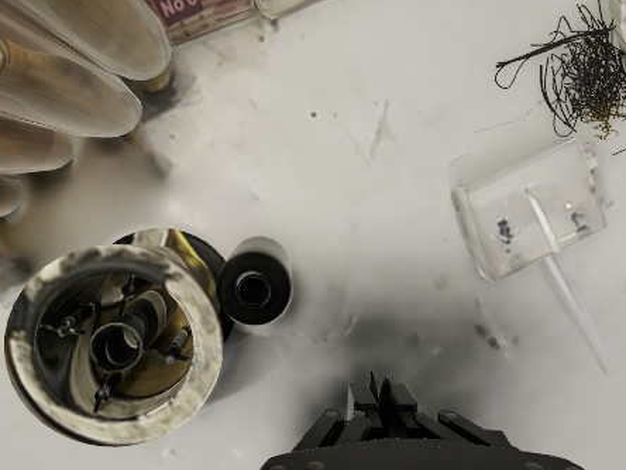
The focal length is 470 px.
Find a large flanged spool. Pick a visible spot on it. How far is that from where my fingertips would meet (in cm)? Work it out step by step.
Where the fingertips would meet: pixel (374, 401), depth ~ 19.4 cm
Large flanged spool: pixel (109, 339), depth ~ 18.1 cm
Forward = object depth - fingertip depth = 18.1 - 19.4 = -1.3 cm
Right of the fingertips ~ -10.5 cm
Down from the fingertips ~ -2.8 cm
Total distance = sqrt(forward**2 + right**2 + down**2) = sqrt((-1.3)**2 + (-10.5)**2 + (-2.8)**2) = 10.9 cm
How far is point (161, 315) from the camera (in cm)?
19.8
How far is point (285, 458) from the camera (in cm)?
12.8
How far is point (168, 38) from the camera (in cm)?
20.4
